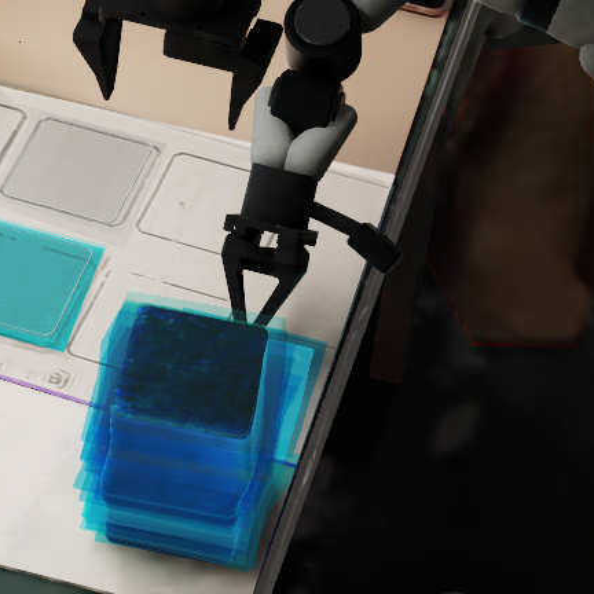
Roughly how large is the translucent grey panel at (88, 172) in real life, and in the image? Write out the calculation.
Actual size ≈ 12.3 cm
Endpoints: (15, 152), (144, 189)
Size in the image = √((144 - 15)² + (189 - 152)²) = 134 px
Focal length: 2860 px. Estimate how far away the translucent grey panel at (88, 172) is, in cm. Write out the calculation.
Distance from the camera = focal length · actual size / size in the image = 2860 · 12.3 / 134 = 262.5 cm
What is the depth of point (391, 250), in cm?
231.2
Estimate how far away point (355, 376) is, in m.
3.442
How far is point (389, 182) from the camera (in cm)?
256.9
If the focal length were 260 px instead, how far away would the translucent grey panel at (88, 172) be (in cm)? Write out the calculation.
Distance from the camera = focal length · actual size / size in the image = 260 · 12.3 / 134 = 23.9 cm
